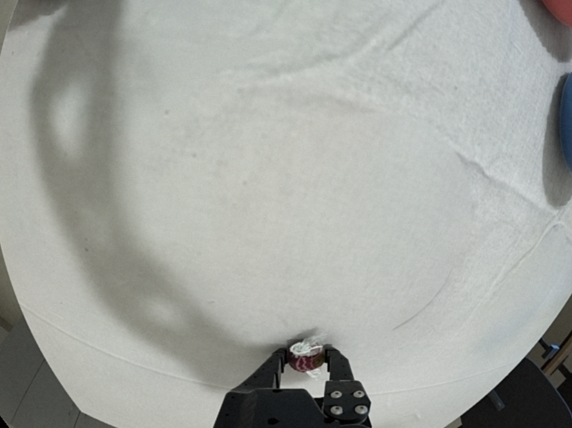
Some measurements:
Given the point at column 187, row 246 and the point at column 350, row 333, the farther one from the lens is the point at column 350, row 333.
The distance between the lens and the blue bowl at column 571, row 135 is 9cm.
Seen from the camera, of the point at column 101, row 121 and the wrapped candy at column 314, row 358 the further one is the wrapped candy at column 314, row 358.
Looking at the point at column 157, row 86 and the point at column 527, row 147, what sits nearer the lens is the point at column 157, row 86.
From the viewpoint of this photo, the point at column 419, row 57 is 10cm away.
